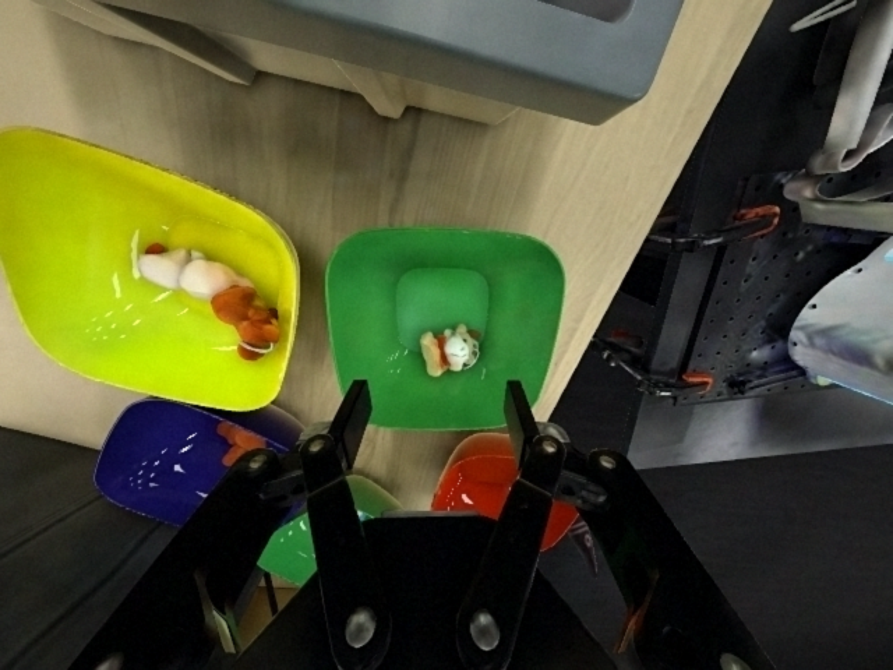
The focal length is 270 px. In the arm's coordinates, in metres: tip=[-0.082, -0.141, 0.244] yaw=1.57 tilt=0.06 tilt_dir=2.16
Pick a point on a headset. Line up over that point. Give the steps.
Headset: at (844, 46)
Going straight down, the gripper lands at: (434, 294)
Gap right in the image ~ 0.334 m
Gap up in the image ~ 0.202 m
Image right, in the arm's axes = (cos(yaw), sin(yaw)) = (cos(1.57), sin(1.57)) = (0.001, 1.000)
Image up, in the arm's axes = (-sin(yaw), cos(yaw)) = (-1.000, 0.001)
Move = gap right * image right + gap up * image up = 0.334 * (0.001, 1.000) + 0.202 * (-1.000, 0.001) = (-0.202, 0.334) m
New position = tip + move = (-0.082, -0.141) + (-0.202, 0.334) = (-0.284, 0.193) m
Length of the move = sqrt((-0.202)**2 + 0.334**2) = 0.390 m
Already lined up (within 0.02 m)? 0.390 >= 0.02, so no
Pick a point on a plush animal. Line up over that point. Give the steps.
Plush animal: at (454, 342)
Going straight down, the gripper lands at: (434, 294)
Gap right in the image ~ 0.020 m
Gap up in the image ~ -0.045 m
Image right, in the arm's axes = (cos(yaw), sin(yaw)) = (cos(1.57), sin(1.57)) = (0.001, 1.000)
Image up, in the arm's axes = (-sin(yaw), cos(yaw)) = (-1.000, 0.001)
Move = gap right * image right + gap up * image up = 0.020 * (0.001, 1.000) + (-0.045) * (-1.000, 0.001) = (0.045, 0.020) m
New position = tip + move = (-0.082, -0.141) + (0.045, 0.020) = (-0.037, -0.121) m
Length of the move = sqrt(0.045**2 + 0.020**2) = 0.049 m
Already lined up (within 0.02 m)? 0.049 >= 0.02, so no
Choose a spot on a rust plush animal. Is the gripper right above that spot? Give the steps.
Rust plush animal: at (260, 324)
Going straight down, the gripper lands at: (434, 294)
Gap right in the image ~ -0.165 m
Gap up in the image ~ -0.011 m
Image right, in the arm's axes = (cos(yaw), sin(yaw)) = (cos(1.57), sin(1.57)) = (0.001, 1.000)
Image up, in the arm's axes = (-sin(yaw), cos(yaw)) = (-1.000, 0.001)
Move = gap right * image right + gap up * image up = -0.165 * (0.001, 1.000) + (-0.011) * (-1.000, 0.001) = (0.011, -0.165) m
New position = tip + move = (-0.082, -0.141) + (0.011, -0.165) = (-0.071, -0.306) m
Length of the move = sqrt(0.011**2 + (-0.165)**2) = 0.165 m
Lined up (within 0.02 m)? 0.165 >= 0.02, so no
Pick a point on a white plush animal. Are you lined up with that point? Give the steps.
White plush animal: at (214, 281)
Going straight down, the gripper lands at: (434, 294)
Gap right in the image ~ -0.202 m
Gap up in the image ~ 0.028 m
Image right, in the arm's axes = (cos(yaw), sin(yaw)) = (cos(1.57), sin(1.57)) = (0.001, 1.000)
Image up, in the arm's axes = (-sin(yaw), cos(yaw)) = (-1.000, 0.001)
Move = gap right * image right + gap up * image up = -0.202 * (0.001, 1.000) + 0.028 * (-1.000, 0.001) = (-0.028, -0.202) m
New position = tip + move = (-0.082, -0.141) + (-0.028, -0.202) = (-0.110, -0.343) m
Length of the move = sqrt((-0.028)**2 + (-0.202)**2) = 0.204 m
Lined up (within 0.02 m)? 0.204 >= 0.02, so no
